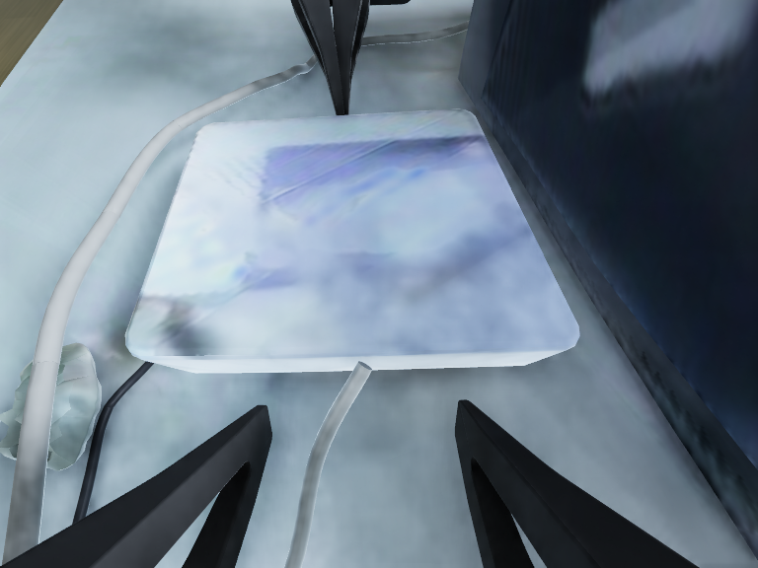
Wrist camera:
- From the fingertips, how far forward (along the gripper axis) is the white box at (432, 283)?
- 0.020 metres
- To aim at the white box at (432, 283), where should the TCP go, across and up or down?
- Right: 0.023 metres, then up: 0.038 metres
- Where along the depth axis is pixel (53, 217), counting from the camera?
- 0.152 metres
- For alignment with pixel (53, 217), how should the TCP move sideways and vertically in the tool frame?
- Left: 0.175 metres, then up: 0.052 metres
